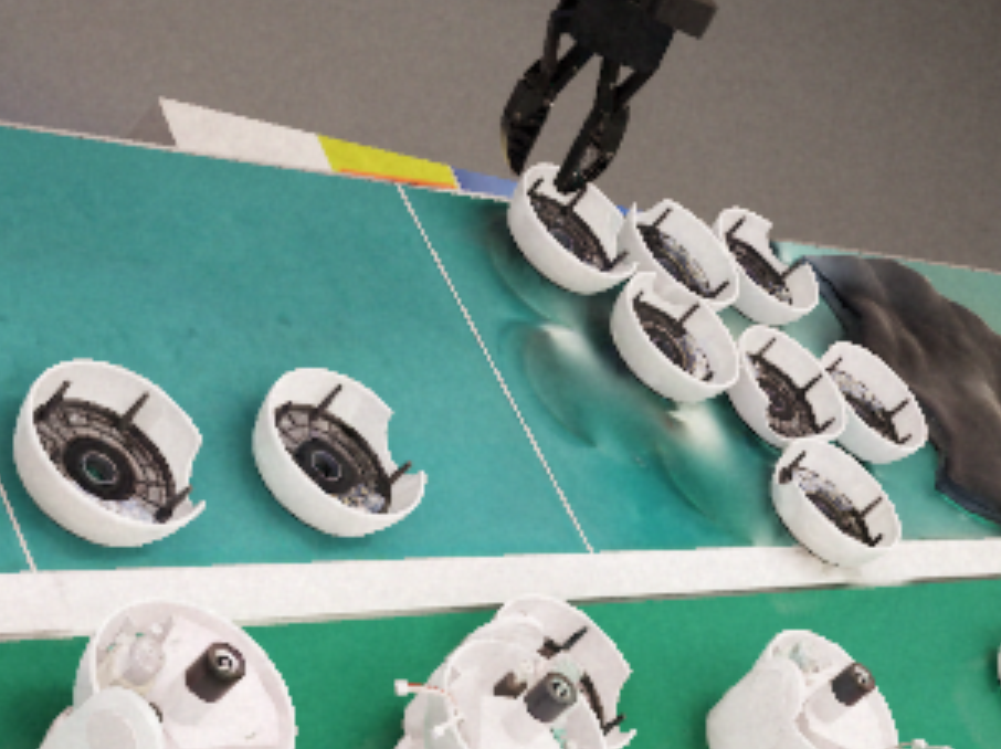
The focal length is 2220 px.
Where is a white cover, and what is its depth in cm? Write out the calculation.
Position in the image: (571, 256)
Endpoints: (519, 182), (618, 281)
Size in pixels = √((618 - 519)² + (281 - 182)²) = 140 px
Physical size ≈ 11.2 cm
Distance = focal length · physical size / size in pixels = 2220 · 11.2 / 140 = 177.6 cm
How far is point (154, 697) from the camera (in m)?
1.13
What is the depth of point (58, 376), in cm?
129.4
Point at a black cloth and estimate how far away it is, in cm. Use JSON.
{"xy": [966, 419], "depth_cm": 209.5}
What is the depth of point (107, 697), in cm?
108.5
